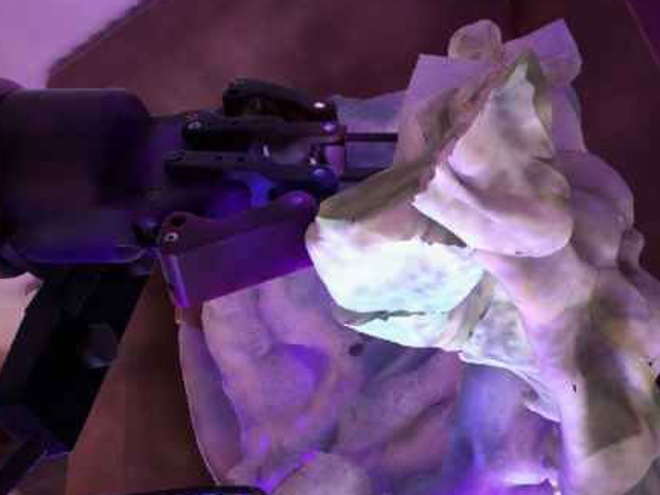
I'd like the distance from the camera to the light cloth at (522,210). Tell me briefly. About 195 mm.
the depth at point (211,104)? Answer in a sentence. Its depth is about 787 mm.
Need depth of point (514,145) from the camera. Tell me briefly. 194 mm, roughly.
